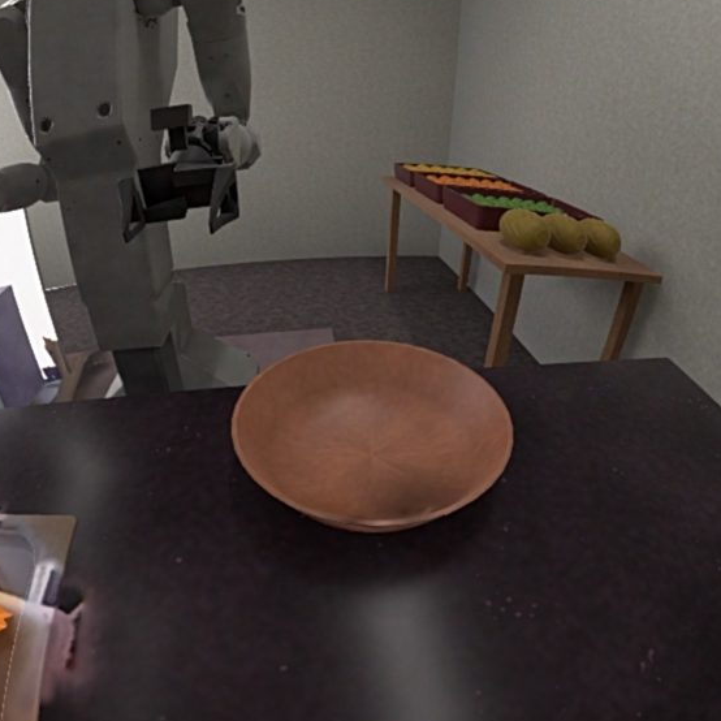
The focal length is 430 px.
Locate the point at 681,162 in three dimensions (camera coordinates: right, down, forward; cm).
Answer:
(102.0, -67.3, 102.1)

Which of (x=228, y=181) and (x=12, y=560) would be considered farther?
(x=228, y=181)

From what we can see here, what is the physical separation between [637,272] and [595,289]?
425 millimetres

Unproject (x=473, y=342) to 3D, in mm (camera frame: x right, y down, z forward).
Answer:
(589, -96, 2204)

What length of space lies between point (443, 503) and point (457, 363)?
11.9 cm

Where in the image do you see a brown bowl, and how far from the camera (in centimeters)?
(436, 414), 32.8 centimeters

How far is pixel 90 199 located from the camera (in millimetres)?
674

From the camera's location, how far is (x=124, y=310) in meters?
0.81

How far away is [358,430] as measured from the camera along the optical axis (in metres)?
0.32

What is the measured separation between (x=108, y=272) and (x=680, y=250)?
158.5cm

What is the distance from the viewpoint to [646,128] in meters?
1.14

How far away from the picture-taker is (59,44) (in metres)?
0.46

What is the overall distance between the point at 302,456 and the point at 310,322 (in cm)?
208.3

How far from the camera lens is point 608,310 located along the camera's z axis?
1.50 metres

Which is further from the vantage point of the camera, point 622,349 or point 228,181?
point 622,349

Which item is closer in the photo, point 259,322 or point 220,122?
point 220,122

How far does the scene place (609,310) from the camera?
4.908 feet

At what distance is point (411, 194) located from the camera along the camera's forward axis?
6.163 ft
